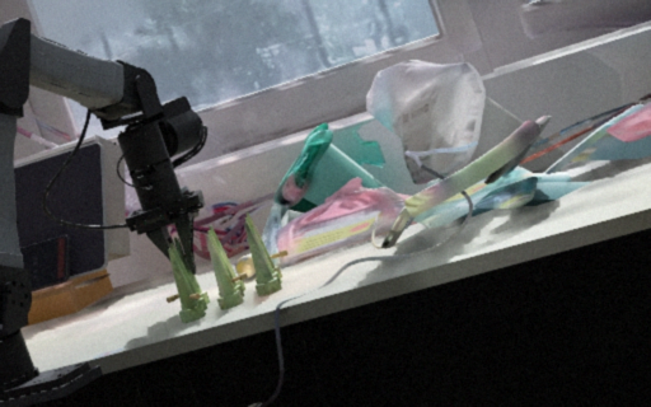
Operator: What distance is pixel (157, 397) from the camera at? (in meters)
Robot: Around 3.56m.
Operator: What distance is pixel (472, 352) from the camera at? (in meters)
Robot: Around 3.84m.
Operator: What distance is pixel (608, 223) from the camera at? (in meters)
Robot: Around 3.05m.
